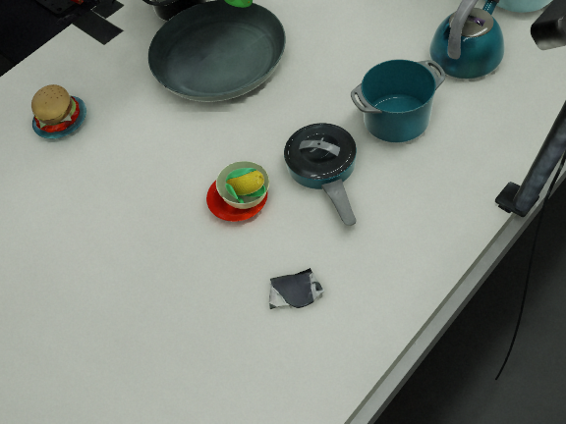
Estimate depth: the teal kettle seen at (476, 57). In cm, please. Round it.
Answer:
113 centimeters
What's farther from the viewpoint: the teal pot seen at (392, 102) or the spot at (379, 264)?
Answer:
the teal pot seen at (392, 102)
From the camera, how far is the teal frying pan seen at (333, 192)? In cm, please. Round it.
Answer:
104 centimeters
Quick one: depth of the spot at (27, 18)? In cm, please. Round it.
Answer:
146 centimeters
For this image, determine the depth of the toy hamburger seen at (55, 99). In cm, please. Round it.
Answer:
116 centimeters
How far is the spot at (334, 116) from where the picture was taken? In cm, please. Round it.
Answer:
115 centimeters
